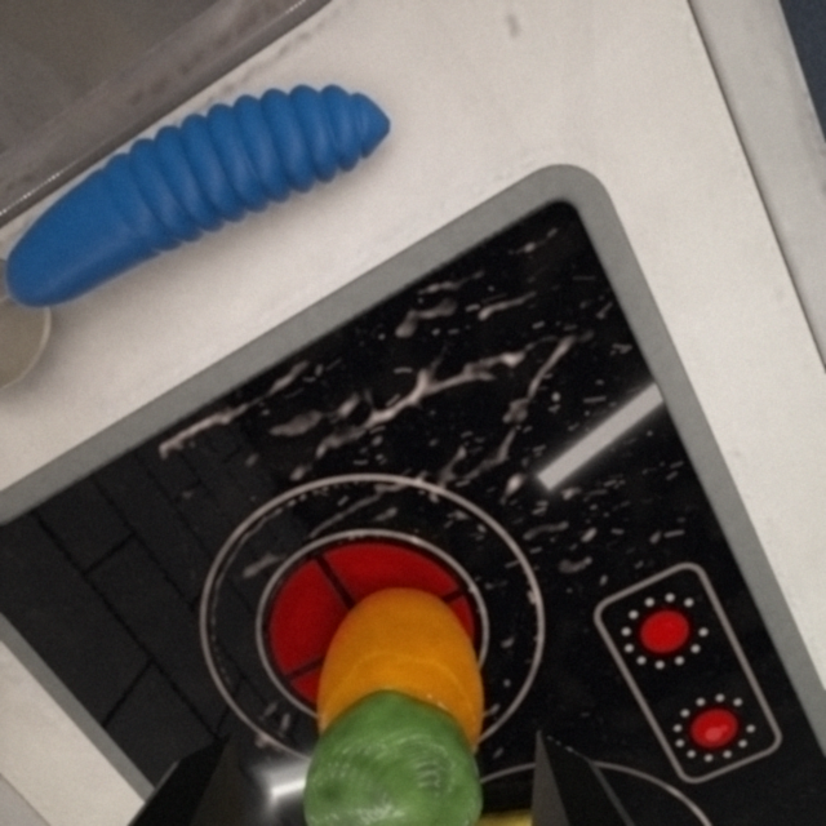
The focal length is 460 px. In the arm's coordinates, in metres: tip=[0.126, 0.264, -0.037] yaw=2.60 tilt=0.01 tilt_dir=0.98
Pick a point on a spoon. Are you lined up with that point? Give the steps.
Spoon: at (316, 137)
Where the gripper would land: (388, 751)
Offset right in the picture: about -0.014 m
Offset up in the picture: about 0.121 m
Picture right, in the arm's axes = (cos(yaw), sin(yaw)) = (cos(2.60), sin(2.60)) = (-0.857, 0.516)
Picture up, in the arm's axes = (-sin(yaw), cos(yaw)) = (-0.516, -0.857)
Move = offset right * picture right + offset up * picture up = -0.014 * (-0.857, 0.516) + 0.121 * (-0.516, -0.857) = (-0.050, -0.111) m
Target = tip + move = (0.126, 0.264) + (-0.050, -0.111) = (0.076, 0.153) m
Length of the move = sqrt((-0.050)^2 + (-0.111)^2) = 0.122 m
Lined up (within 0.02 m)? 0.122 >= 0.02, so no
